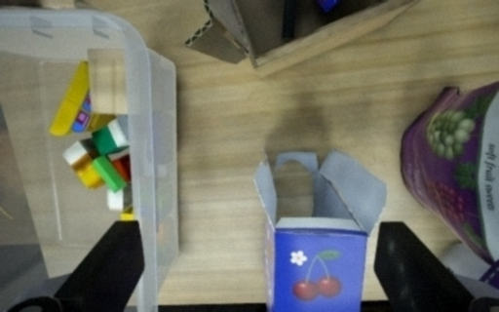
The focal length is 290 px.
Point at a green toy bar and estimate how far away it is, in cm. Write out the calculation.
Pixel: (114, 175)
Endpoints: (96, 158), (121, 189)
Span in the image = √((121 − 96)² + (189 − 158)²) = 40 px
Physical span ≈ 5.1 cm
Distance from the camera = focal length × physical span / span in the image = 290 × 5.1 / 40 = 37.0 cm
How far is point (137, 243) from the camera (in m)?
0.10
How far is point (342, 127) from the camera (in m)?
0.36
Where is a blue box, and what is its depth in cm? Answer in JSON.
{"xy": [326, 263], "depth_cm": 21.7}
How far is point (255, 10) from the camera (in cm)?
34.1
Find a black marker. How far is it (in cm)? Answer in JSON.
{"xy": [288, 20], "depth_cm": 32.6}
